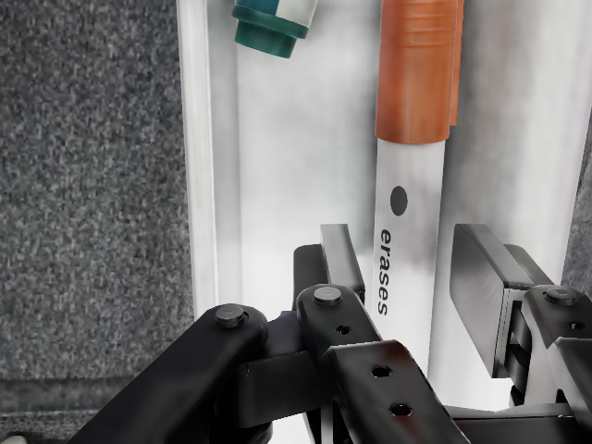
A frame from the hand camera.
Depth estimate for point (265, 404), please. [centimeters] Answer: Approximately 11.6 centimeters.
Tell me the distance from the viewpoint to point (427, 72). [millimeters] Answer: It's 150 millimeters away.
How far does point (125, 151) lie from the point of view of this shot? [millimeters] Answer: Depth: 920 millimeters.
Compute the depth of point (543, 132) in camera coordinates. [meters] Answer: Point (543, 132) sits about 0.156 meters away.
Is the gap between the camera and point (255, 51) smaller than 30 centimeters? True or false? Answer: True
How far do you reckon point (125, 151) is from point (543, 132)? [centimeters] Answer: approx 82.7 centimeters
